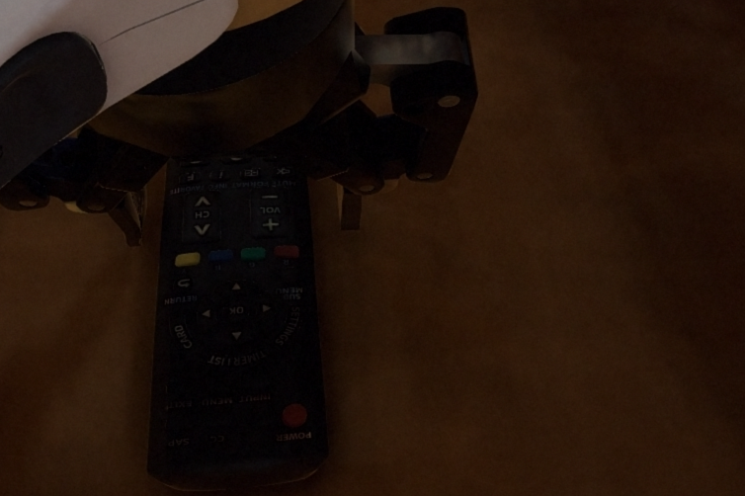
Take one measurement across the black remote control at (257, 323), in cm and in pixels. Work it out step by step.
True size ≈ 5.1 cm
Endpoints: (154, 325), (318, 322)
Size in pixels = √((318 − 154)² + (325 − 322)²) = 164 px
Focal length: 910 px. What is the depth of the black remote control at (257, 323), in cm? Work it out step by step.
Depth = focal length × true size / size in pixels = 910 × 5.1 / 164 = 28.3 cm
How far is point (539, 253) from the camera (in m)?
0.339
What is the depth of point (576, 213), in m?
0.354
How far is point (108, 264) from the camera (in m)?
0.326
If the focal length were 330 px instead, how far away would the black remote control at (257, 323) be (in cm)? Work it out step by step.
Depth = focal length × true size / size in pixels = 330 × 5.1 / 164 = 10.3 cm
